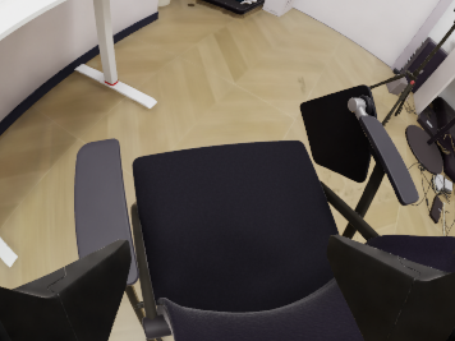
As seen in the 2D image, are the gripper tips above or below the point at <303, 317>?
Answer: Above
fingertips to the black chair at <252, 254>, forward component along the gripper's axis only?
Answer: 37 cm
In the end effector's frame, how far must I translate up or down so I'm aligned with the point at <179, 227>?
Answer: 17 cm down
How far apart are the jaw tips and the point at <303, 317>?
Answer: 25 cm
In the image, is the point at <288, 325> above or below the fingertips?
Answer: Below
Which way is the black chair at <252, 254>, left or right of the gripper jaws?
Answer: Right
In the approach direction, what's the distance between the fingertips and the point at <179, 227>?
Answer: 39 cm
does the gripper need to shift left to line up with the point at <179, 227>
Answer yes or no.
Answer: Yes
